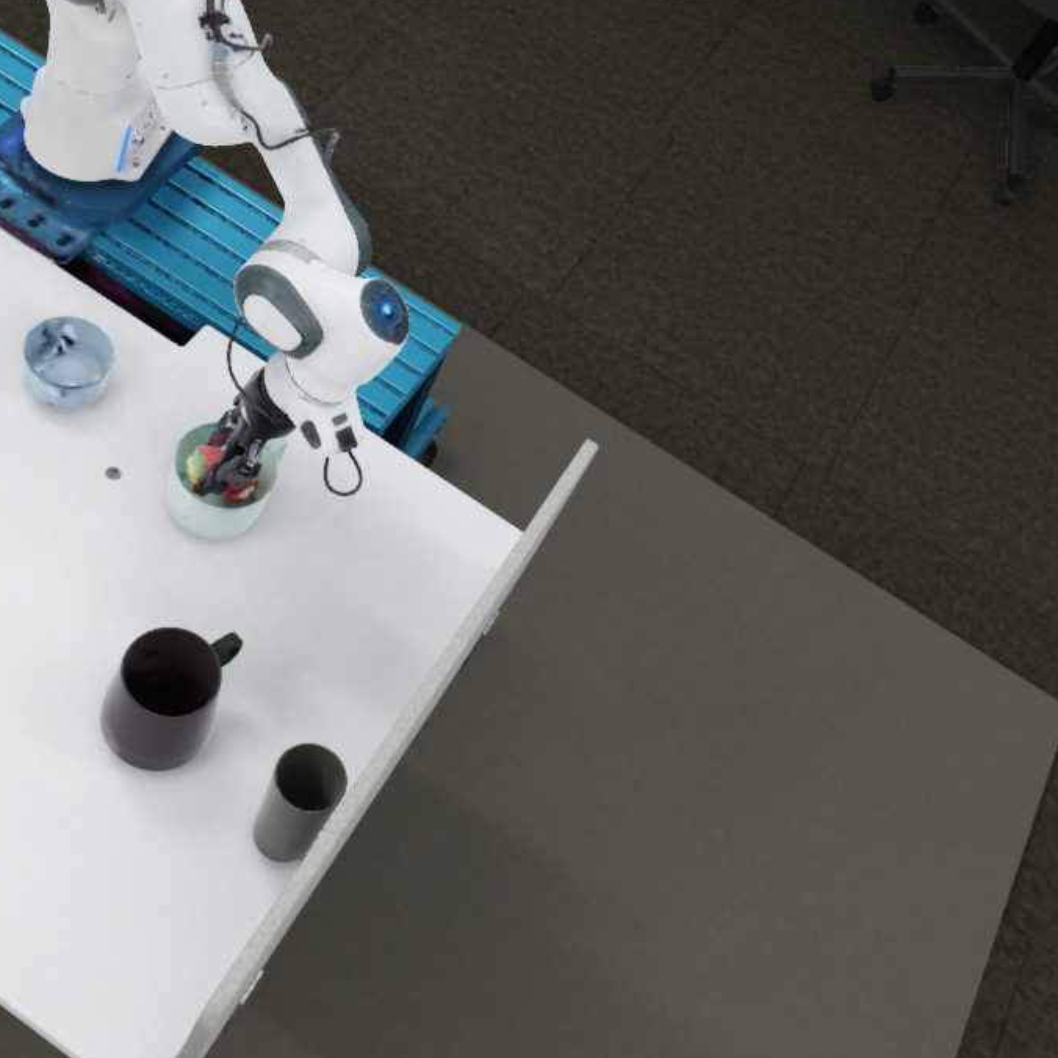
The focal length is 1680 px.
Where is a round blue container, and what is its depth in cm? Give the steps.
Location: (61, 379)
Opposite edges: (68, 316), (68, 408)
Apparent span = 408 - 316 = 92 px
True span ≈ 11.9 cm
Depth = focal length · true span / apparent span = 1680 · 11.9 / 92 = 217.3 cm
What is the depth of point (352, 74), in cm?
343.5
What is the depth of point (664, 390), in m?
3.14
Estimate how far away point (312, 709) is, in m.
1.91
